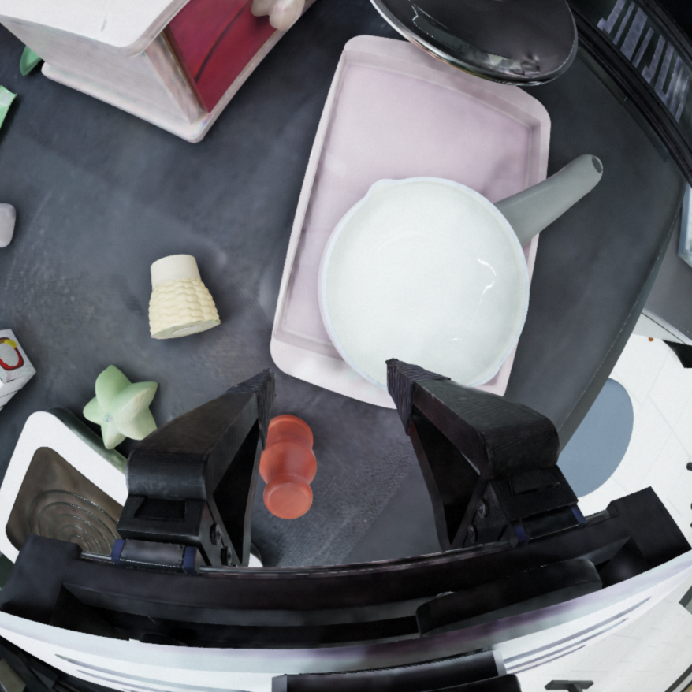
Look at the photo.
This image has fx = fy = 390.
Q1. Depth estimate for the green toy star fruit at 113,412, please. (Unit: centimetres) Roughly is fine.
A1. 18 cm

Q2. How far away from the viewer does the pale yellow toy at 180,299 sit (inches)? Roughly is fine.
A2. 7 in

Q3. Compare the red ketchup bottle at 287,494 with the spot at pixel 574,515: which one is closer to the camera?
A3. the spot at pixel 574,515

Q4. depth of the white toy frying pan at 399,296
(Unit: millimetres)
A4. 218 mm

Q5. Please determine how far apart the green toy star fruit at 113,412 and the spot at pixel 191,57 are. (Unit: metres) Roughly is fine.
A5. 0.18 m

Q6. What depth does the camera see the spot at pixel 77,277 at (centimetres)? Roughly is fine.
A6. 19 cm

